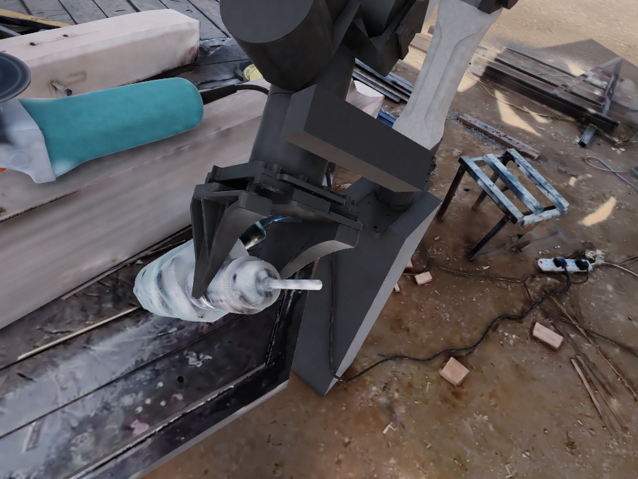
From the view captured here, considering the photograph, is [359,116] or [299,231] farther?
[299,231]

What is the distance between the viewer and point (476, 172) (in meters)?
1.560

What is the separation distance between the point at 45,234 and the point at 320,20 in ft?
1.202

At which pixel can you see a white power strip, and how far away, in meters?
(547, 264), 1.715 meters

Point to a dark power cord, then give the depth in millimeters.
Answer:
(331, 338), 991 millimeters

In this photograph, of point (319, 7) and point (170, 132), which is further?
point (170, 132)

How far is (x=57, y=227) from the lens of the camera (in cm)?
44.8

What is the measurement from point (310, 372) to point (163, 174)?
0.813 meters

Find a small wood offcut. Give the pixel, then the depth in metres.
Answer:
[458, 369], 1.332 metres

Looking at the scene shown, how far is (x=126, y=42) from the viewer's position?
2.417 ft

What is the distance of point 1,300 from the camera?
0.452 m

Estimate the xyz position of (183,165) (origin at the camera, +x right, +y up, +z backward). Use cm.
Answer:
(-16.9, 9.2, -53.3)

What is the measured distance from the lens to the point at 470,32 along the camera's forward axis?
0.502m

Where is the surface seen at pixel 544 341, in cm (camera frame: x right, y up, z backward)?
(79.9, -36.3, -150.0)

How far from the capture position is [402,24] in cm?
29.7

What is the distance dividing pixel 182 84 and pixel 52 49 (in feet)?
0.995

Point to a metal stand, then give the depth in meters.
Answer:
(531,203), 1.506 meters

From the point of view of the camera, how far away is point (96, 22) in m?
0.745

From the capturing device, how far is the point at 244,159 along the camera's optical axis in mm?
634

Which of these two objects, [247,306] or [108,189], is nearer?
[247,306]
